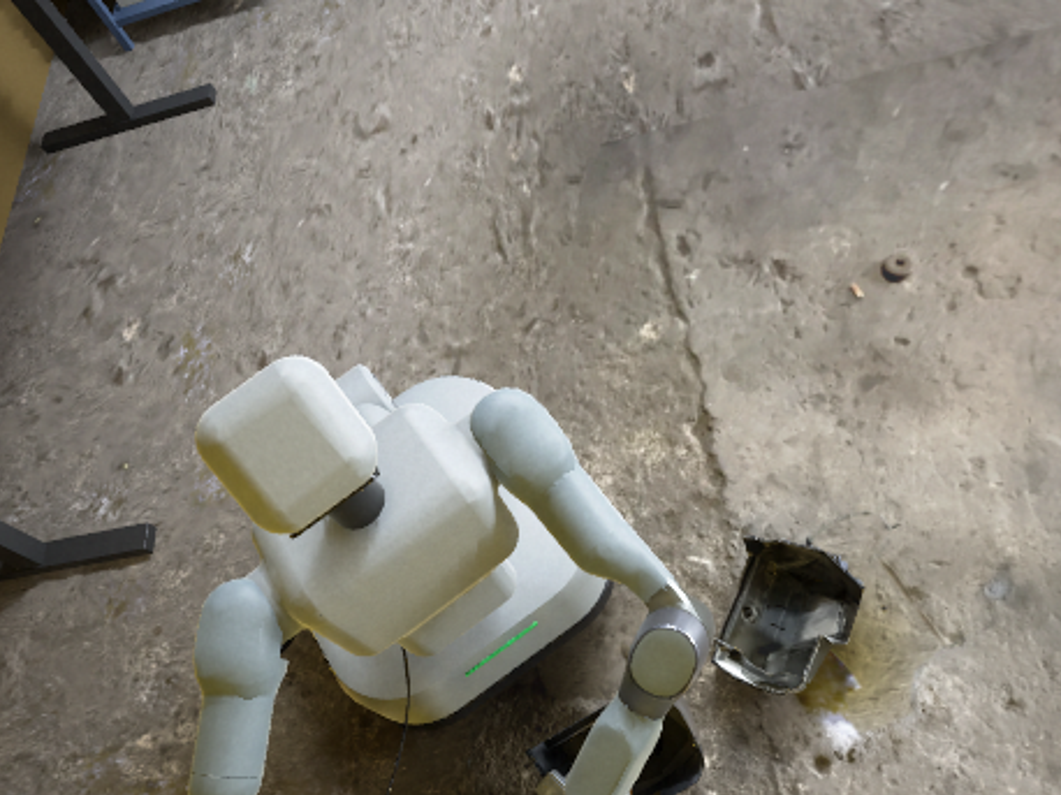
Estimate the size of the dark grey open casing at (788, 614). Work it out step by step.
True size: about 27.7 cm
Edge pixels: (766, 690), (809, 547)
Apparent size = sqrt((809 - 766)^2 + (690 - 547)^2) = 149 px
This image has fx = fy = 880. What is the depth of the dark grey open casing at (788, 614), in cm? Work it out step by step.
Depth = focal length * true size / apparent size = 880 * 27.7 / 149 = 163.6 cm
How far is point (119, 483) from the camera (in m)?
2.273
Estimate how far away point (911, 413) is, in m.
1.797
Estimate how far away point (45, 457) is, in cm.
238.4
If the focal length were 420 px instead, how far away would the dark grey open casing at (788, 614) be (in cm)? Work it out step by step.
Depth = focal length * true size / apparent size = 420 * 27.7 / 149 = 78.1 cm
